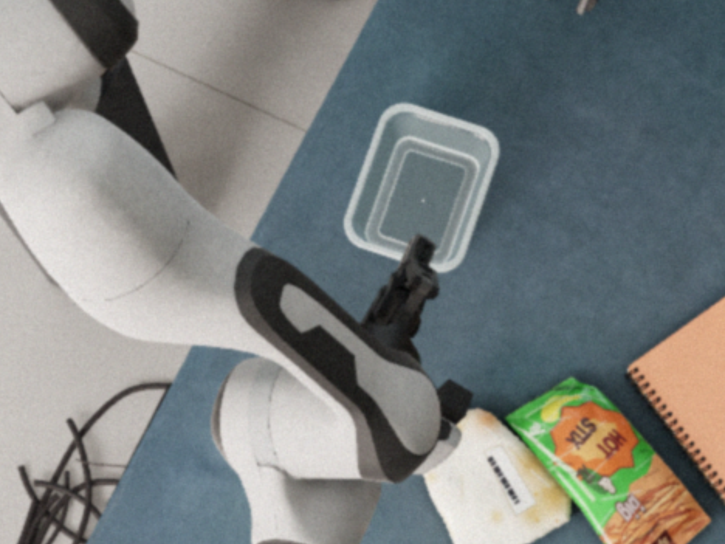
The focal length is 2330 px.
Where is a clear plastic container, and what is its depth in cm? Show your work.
Location: (411, 149)
Edges: (396, 260), (446, 116)
Size in the image = sqrt((446 - 396)^2 + (260 - 116)^2) = 152 px
Physical size ≈ 14.4 cm
Distance = focal length * physical size / size in the image = 2330 * 14.4 / 152 = 220.7 cm
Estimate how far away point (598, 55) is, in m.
2.24
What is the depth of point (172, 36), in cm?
300.3
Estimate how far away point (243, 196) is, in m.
2.95
